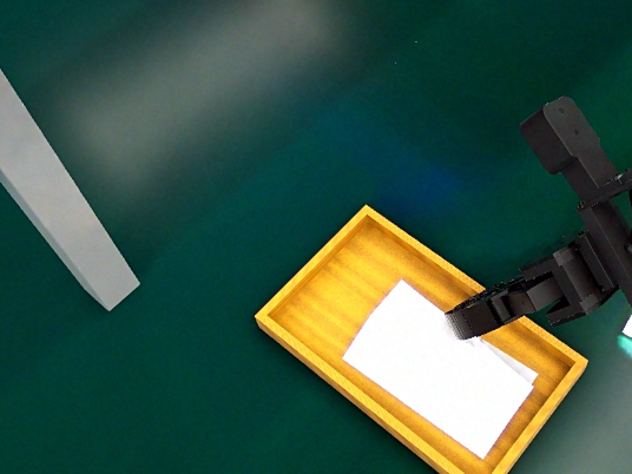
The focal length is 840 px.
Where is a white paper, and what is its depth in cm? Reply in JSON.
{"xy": [441, 369], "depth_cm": 76.1}
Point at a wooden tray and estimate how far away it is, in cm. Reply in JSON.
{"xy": [320, 366], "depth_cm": 76.6}
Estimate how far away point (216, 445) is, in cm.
75.3
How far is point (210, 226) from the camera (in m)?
0.873
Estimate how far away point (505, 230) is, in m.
0.869
